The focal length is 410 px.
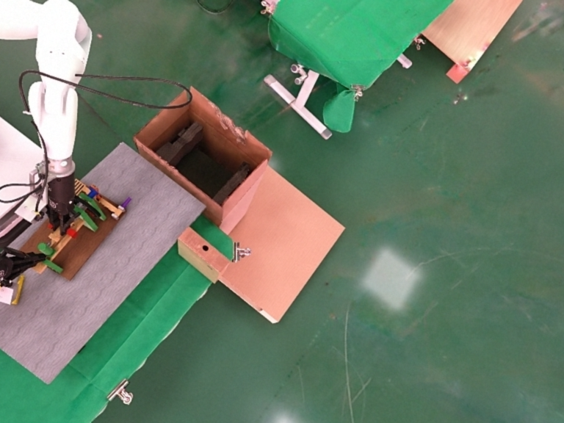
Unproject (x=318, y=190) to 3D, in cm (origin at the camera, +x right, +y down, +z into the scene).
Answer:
(22.7, -12.9, 250.9)

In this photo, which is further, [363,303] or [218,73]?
[218,73]

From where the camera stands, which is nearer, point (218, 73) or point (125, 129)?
point (125, 129)

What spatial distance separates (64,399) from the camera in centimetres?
132.3

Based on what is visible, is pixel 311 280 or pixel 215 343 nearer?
pixel 215 343

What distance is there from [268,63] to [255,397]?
203.6cm

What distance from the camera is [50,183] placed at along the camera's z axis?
3.295ft

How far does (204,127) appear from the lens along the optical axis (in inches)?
67.23

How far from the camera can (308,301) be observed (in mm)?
2280

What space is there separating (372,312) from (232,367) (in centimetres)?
84.7

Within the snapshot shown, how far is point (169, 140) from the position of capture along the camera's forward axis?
1709mm

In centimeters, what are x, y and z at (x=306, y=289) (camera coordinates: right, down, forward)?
(14.1, 44.2, 229.9)

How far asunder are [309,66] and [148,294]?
134.3cm

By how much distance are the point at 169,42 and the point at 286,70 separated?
76.4cm

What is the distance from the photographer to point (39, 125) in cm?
88.4

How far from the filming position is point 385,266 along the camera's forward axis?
245.3 cm

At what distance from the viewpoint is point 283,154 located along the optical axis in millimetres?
2532
